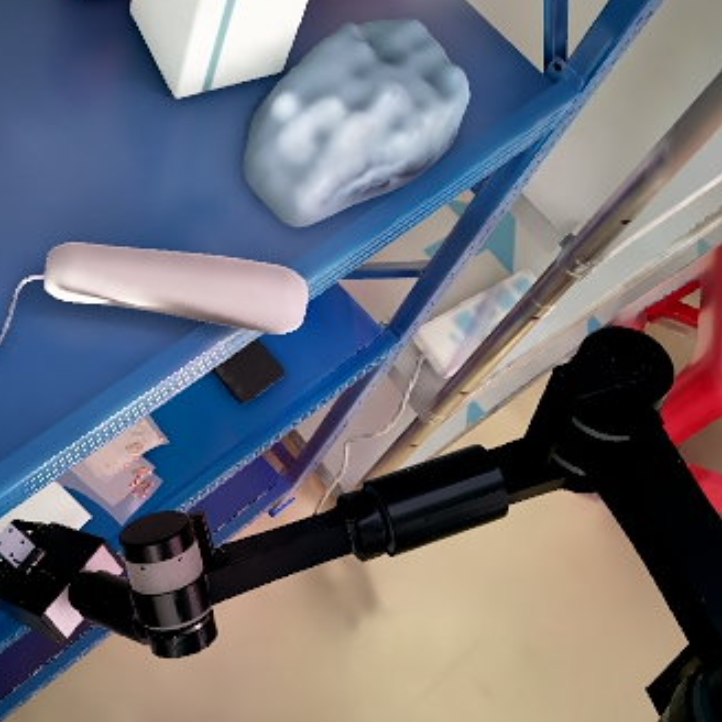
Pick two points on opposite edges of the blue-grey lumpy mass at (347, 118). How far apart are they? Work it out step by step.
True size ≈ 13.2 cm
Endpoints: (298, 63), (406, 184)
Size in the image = √((406 − 298)² + (184 − 63)²) = 162 px
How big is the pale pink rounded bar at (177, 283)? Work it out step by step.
True size ≈ 18.6 cm
Endpoints: (46, 262), (305, 304)
Size in the image = √((305 − 46)² + (304 − 262)²) = 262 px
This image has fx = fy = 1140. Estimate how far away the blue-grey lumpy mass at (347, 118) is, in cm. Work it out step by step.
Distance from the camera = focal length × true size / size in the image = 1140 × 13.2 / 162 = 92.9 cm
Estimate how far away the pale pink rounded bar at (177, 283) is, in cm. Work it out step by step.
Distance from the camera = focal length × true size / size in the image = 1140 × 18.6 / 262 = 80.9 cm
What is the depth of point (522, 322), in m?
1.377
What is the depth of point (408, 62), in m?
0.934
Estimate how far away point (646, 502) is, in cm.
86.8
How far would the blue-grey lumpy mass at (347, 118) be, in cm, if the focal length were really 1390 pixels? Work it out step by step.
Distance from the camera = focal length × true size / size in the image = 1390 × 13.2 / 162 = 113.3 cm
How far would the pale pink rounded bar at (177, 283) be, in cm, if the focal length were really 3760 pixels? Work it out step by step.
Distance from the camera = focal length × true size / size in the image = 3760 × 18.6 / 262 = 266.9 cm
